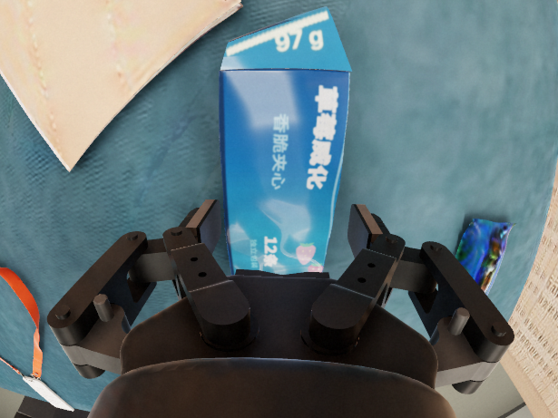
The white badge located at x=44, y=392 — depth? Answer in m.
0.294 m
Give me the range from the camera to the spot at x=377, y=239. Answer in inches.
4.3 in
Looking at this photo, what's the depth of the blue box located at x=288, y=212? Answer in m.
0.134 m
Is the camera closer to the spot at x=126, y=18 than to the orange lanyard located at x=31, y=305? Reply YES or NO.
YES
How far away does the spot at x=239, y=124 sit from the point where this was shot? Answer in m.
0.112 m
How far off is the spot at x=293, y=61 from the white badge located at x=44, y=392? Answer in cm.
57.1 cm
